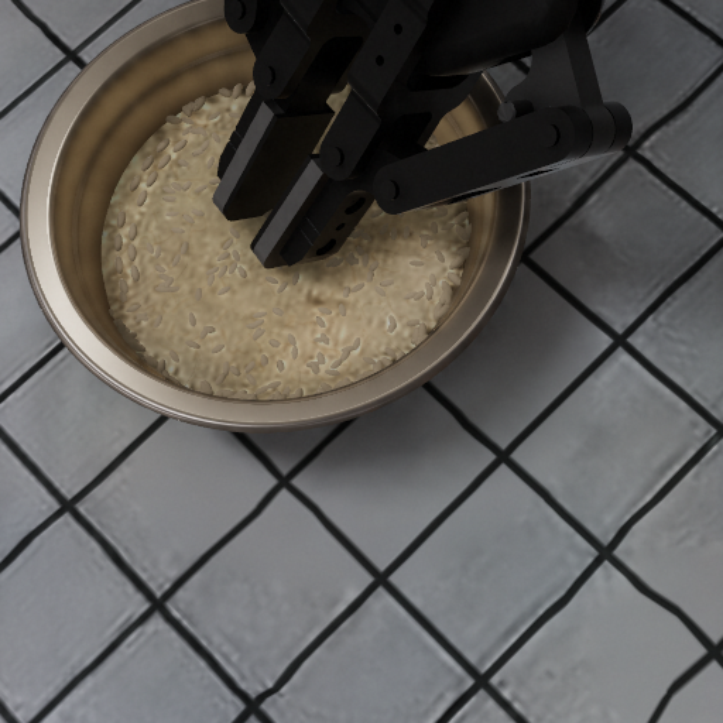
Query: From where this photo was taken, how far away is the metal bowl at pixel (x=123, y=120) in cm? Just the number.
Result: 37.7
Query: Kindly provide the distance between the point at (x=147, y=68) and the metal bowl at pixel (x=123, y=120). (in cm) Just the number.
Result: 1.6
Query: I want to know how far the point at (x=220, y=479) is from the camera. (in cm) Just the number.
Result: 36.8
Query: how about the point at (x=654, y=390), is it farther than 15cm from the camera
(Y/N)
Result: Y
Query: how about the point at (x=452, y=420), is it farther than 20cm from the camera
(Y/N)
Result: Y
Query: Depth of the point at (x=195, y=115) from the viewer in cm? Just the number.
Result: 38.9
